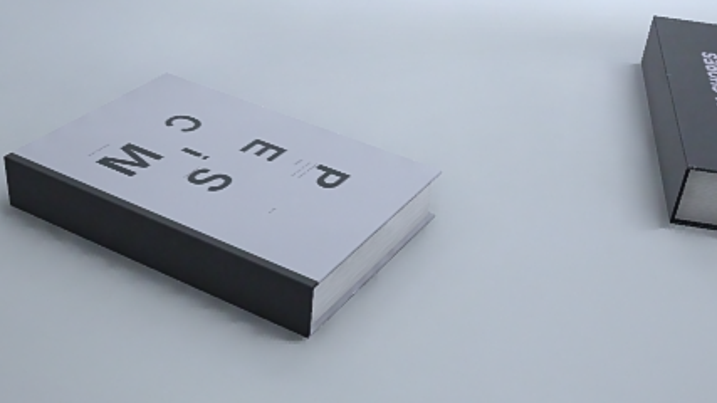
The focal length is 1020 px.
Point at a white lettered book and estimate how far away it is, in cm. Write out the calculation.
Position in the image: (193, 197)
Edges: (42, 136), (390, 260)
Apparent size = sqrt((390 - 42)**2 + (260 - 136)**2) = 369 px
Actual size ~ 22.5 cm
Depth = focal length * actual size / apparent size = 1020 * 22.5 / 369 = 62.2 cm
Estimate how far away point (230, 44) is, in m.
0.843
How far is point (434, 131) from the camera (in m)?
0.748
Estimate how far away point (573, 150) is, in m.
0.743
